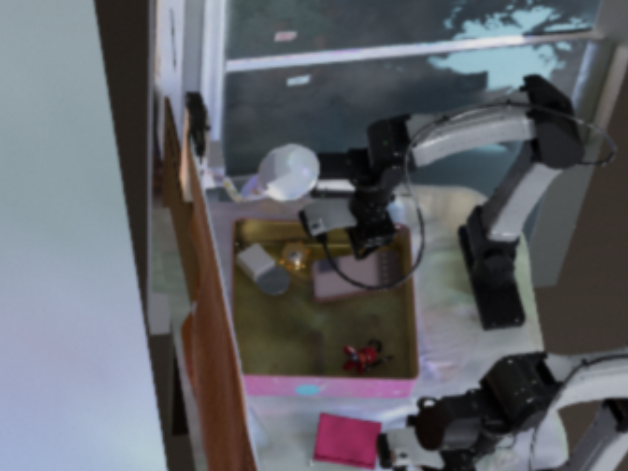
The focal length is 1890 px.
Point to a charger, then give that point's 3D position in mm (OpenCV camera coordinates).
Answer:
(268, 277), at (-74, 68, 3033)

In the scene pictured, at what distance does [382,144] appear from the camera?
2721 millimetres

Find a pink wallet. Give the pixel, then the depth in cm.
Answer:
[357, 440], 285.3 cm

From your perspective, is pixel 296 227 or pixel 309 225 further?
pixel 296 227

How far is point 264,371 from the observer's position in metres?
2.948

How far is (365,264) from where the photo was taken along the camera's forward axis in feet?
10.062

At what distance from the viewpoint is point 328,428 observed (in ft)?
9.366

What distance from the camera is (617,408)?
100.12 inches

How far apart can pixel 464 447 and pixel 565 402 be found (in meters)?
0.141

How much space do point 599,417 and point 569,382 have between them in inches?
9.24

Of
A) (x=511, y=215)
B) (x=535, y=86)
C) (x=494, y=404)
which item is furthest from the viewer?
(x=511, y=215)

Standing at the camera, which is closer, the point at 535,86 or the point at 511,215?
the point at 535,86

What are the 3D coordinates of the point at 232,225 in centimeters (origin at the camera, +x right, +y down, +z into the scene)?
(-13.0, -1.6, 302.0)

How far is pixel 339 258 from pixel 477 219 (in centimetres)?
25.5

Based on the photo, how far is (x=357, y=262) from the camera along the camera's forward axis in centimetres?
306.8

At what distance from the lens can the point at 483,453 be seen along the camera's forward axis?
7.853 ft

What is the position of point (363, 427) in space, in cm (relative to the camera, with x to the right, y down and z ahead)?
(7.5, 29.0, 285.6)

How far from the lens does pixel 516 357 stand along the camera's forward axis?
233.8 cm

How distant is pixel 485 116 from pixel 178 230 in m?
0.590
